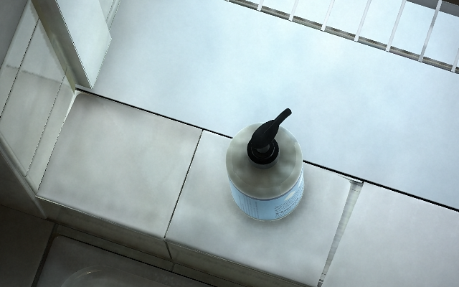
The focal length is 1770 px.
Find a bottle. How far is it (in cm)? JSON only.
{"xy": [274, 191], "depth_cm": 150.7}
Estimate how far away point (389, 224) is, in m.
1.615
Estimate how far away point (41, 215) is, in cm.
170.7
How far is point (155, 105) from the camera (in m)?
1.652
